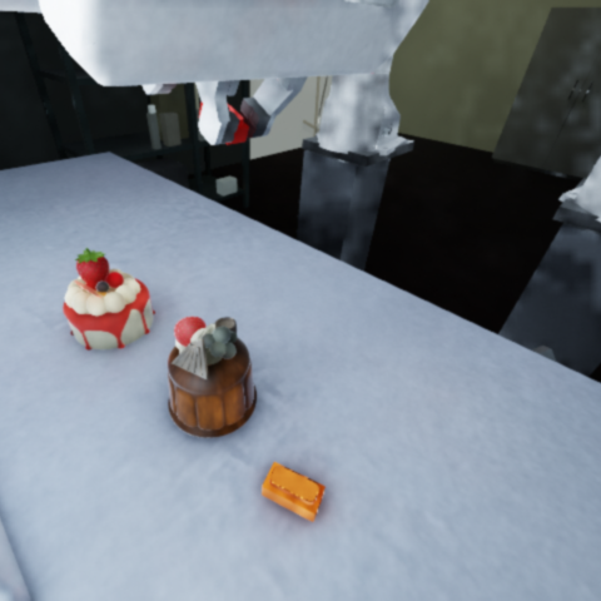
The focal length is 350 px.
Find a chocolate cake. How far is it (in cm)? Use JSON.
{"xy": [199, 374], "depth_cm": 20.0}
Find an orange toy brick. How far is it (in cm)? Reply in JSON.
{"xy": [296, 495], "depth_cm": 18.5}
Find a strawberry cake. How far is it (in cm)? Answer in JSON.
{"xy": [92, 313], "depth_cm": 26.3}
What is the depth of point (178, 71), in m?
0.144
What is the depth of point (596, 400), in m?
0.259
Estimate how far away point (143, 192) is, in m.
0.550
